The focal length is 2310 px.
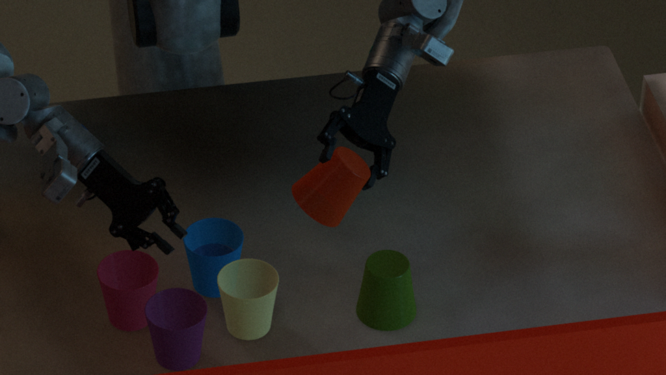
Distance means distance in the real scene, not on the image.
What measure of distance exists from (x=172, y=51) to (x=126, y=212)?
0.551 metres

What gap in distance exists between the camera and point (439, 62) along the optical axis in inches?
113.89

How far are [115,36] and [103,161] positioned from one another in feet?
2.682

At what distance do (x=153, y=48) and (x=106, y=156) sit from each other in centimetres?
75.4

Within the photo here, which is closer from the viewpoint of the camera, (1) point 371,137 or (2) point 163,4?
(1) point 371,137

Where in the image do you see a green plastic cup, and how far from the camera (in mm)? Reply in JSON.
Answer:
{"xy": [384, 310], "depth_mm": 2930}

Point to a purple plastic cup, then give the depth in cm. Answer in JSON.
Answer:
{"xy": [186, 318], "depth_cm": 290.9}

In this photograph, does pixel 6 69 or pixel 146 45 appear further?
pixel 146 45

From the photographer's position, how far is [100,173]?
2854 millimetres

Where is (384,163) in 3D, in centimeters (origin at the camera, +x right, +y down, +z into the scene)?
(6.5, -3.1, 296.0)

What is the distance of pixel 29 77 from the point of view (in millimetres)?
2874

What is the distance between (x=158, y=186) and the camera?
2841 millimetres

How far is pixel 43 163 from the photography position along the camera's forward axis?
2.793 m

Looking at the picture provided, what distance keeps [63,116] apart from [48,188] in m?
0.151

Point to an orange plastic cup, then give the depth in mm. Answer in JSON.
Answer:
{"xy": [348, 169], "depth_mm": 2907}

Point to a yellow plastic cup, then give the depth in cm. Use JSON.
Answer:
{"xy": [239, 286], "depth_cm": 295.0}

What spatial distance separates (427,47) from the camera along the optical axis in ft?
9.445

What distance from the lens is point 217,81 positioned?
3643mm

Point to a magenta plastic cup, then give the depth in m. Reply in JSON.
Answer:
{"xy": [127, 274], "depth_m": 2.961}

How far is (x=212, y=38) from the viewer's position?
131.72 inches

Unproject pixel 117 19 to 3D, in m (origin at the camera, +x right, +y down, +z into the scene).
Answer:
(-0.339, -0.263, 3.628)

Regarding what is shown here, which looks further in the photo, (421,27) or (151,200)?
(421,27)
